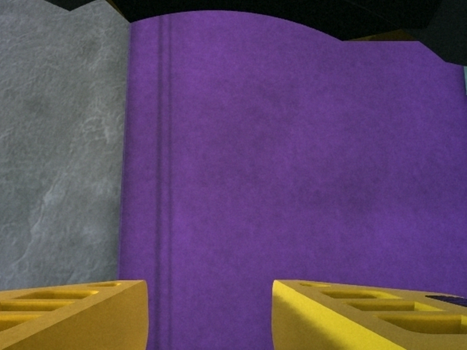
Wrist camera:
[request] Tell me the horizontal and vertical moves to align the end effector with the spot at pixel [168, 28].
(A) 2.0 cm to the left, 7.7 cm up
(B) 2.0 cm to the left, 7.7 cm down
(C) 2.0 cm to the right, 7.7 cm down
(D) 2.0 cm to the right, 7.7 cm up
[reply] A
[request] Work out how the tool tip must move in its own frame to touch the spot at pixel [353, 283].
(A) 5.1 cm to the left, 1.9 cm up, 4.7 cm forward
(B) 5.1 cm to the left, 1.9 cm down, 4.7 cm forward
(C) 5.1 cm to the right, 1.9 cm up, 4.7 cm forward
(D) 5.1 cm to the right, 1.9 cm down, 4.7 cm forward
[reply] D
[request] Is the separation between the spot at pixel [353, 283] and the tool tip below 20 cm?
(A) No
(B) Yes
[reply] B
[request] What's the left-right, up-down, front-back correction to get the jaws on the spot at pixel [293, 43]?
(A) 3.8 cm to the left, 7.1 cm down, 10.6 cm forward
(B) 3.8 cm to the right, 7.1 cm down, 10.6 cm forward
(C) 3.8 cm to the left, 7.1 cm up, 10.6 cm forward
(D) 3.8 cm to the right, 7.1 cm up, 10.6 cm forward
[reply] D
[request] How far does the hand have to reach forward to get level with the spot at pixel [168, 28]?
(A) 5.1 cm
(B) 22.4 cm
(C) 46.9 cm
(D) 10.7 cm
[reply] D
